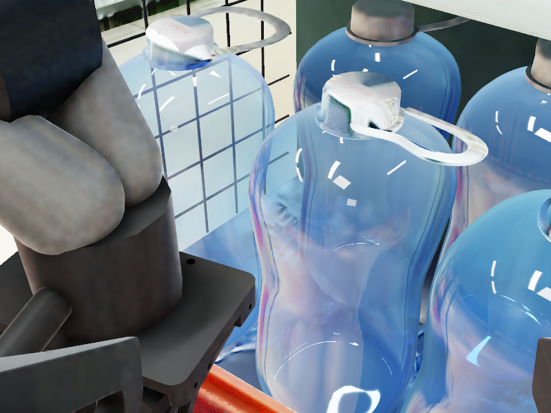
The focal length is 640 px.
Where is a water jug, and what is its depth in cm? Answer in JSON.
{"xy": [355, 260], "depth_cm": 38.7}
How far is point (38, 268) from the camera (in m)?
0.219
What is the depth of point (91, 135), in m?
0.215
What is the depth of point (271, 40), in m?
0.474
